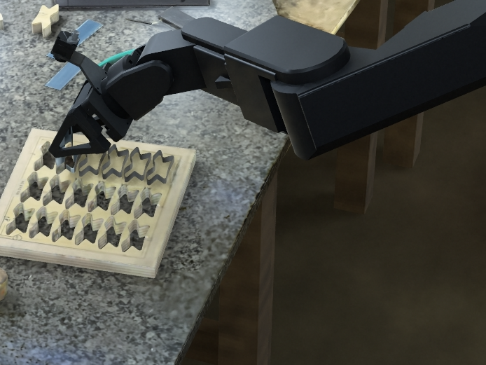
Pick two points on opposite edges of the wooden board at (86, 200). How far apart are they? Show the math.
Actual size ≈ 21.7 cm
Endpoints: (5, 189), (177, 214)
Size in the image = √((177 − 5)² + (214 − 189)²) = 174 px
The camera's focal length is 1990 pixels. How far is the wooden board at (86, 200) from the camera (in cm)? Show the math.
Distance = focal length × actual size / size in the image = 1990 × 21.7 / 174 = 248.2 cm
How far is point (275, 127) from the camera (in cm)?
218.4
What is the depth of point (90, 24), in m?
2.734
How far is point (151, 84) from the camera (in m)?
2.353
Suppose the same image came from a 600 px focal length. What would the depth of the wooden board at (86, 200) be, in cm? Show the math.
Distance = focal length × actual size / size in the image = 600 × 21.7 / 174 = 74.8 cm
